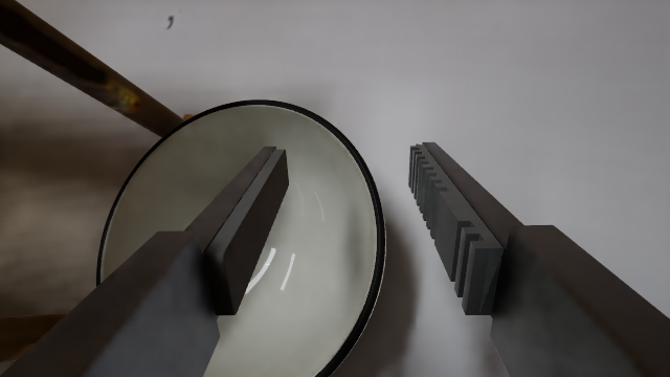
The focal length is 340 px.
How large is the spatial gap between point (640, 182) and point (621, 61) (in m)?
0.062

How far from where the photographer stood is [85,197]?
0.746 ft

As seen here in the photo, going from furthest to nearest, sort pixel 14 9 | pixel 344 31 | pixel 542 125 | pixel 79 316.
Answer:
pixel 344 31 → pixel 542 125 → pixel 14 9 → pixel 79 316

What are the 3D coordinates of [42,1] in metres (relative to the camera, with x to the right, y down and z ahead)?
(-0.267, -0.170, 0.308)

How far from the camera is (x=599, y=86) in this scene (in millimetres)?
164

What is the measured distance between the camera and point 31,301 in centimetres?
21.4

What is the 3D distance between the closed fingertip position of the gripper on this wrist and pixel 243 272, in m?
0.051

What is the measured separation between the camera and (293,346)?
0.462 feet

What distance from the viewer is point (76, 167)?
23.7cm

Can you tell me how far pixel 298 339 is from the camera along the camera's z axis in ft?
0.468

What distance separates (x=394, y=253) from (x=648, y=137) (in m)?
0.126

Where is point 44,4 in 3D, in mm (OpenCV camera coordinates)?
(-263, -166, 305)

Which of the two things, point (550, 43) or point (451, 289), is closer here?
point (451, 289)

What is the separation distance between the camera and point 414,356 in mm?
151

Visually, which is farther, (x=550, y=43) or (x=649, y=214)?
(x=550, y=43)

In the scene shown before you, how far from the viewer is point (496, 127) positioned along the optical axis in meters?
0.171

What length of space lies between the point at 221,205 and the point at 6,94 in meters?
0.344

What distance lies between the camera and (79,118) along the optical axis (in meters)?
0.251

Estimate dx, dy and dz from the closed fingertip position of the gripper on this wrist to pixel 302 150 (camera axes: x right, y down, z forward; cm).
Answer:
(-1.9, -1.1, 5.6)

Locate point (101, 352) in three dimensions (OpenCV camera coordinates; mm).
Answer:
(-20, 14, 28)

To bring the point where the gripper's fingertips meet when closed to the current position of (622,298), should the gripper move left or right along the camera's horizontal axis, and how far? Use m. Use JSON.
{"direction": "right", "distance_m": 0.023}

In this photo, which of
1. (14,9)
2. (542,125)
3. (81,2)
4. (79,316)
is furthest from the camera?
(81,2)

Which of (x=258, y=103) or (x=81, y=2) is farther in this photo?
(x=81, y=2)

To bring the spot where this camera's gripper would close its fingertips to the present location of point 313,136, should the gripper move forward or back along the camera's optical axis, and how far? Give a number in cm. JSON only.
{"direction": "forward", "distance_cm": 4.2}

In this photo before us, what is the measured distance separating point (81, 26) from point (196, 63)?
0.133 m

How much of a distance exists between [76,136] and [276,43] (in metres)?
0.162

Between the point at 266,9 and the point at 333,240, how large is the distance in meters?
0.173
